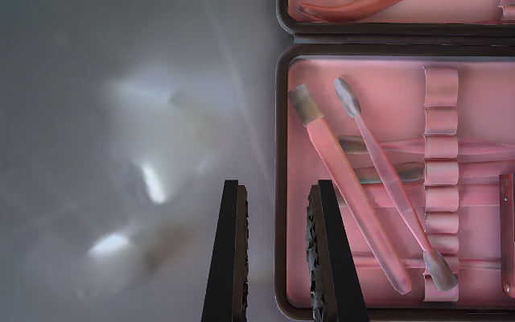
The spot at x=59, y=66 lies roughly 10.5 cm from the fingertips.
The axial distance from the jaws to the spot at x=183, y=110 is 5.0 cm.
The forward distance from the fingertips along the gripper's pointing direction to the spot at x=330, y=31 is 6.0 cm.
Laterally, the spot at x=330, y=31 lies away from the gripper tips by 2.1 cm right.
